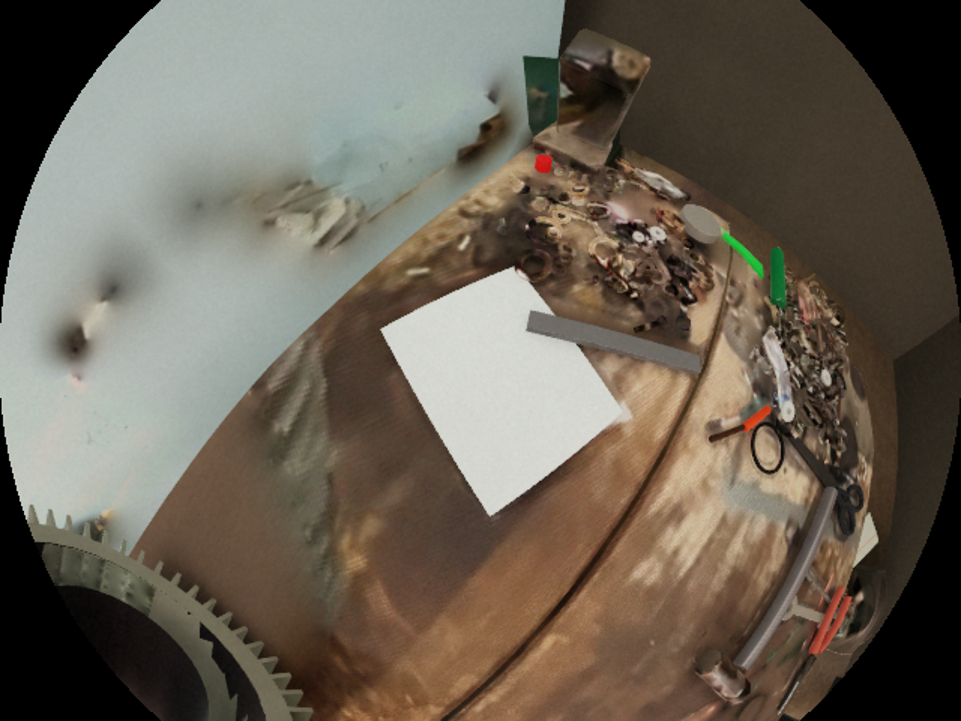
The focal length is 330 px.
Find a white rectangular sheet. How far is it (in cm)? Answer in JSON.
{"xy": [515, 428], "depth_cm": 26.1}
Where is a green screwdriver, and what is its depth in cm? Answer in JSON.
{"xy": [777, 299], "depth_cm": 29.7}
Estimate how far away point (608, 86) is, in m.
0.244
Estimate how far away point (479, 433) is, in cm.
25.9
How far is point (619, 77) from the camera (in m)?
0.235
